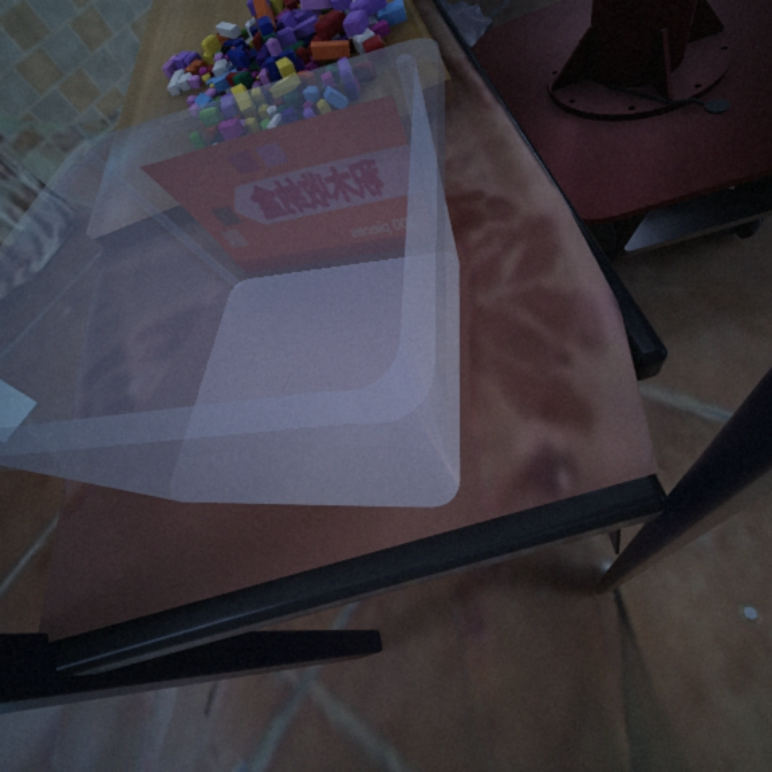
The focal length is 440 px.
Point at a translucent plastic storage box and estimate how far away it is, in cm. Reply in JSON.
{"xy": [325, 312], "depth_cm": 27.0}
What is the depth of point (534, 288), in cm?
23.7
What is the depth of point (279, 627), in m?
0.646
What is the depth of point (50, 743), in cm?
65.5
